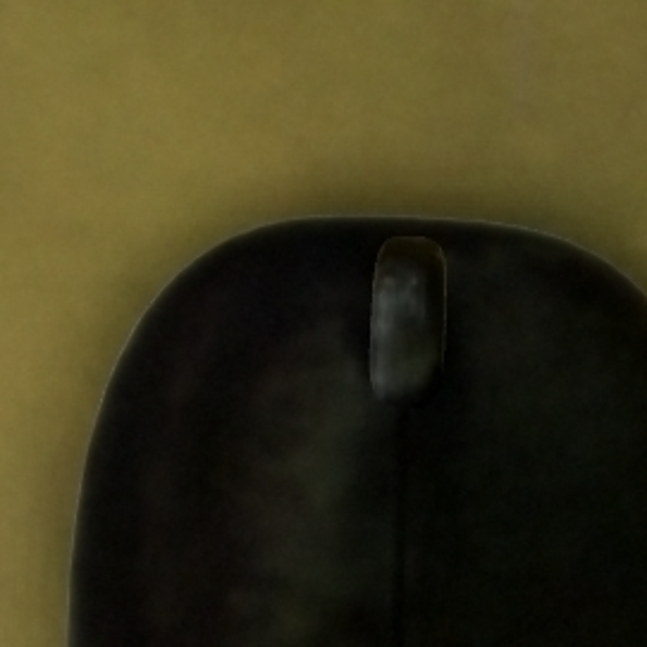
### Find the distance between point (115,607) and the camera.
3.4 inches.

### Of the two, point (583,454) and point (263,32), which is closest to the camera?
Point (583,454).

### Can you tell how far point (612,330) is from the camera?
3.5 inches.

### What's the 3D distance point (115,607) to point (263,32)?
2.2 inches.

